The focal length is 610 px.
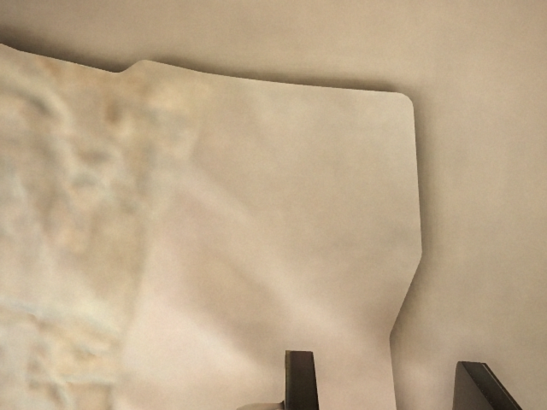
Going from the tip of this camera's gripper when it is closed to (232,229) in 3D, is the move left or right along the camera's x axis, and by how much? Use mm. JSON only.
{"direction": "left", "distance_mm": 41}

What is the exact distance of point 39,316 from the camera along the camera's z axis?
18.1 cm

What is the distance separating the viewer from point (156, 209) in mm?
176

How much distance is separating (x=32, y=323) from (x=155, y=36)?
92 millimetres

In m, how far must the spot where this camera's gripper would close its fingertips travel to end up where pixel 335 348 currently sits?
0.02

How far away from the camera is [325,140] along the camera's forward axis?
6.67 inches

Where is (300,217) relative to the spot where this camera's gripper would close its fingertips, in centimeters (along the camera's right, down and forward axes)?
(-2.2, -4.7, 0.8)

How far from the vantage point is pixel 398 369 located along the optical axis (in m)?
0.19

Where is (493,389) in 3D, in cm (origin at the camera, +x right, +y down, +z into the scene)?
(5.2, 4.4, 14.5)

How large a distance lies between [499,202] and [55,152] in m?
0.13

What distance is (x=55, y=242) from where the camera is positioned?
17.4 centimetres

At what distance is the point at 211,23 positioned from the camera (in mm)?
172

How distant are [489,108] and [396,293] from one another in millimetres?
59

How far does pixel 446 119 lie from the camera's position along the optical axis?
17.4 centimetres

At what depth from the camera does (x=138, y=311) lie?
0.595 ft

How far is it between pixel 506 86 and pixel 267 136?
0.07 m

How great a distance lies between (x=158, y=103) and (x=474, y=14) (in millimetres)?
92

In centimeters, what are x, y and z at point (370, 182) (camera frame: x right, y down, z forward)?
(2.7, -0.6, 17.0)

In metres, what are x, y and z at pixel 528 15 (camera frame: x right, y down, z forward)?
(0.071, -0.053, 0.170)

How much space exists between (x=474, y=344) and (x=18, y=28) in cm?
16.3

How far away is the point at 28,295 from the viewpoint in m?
0.18
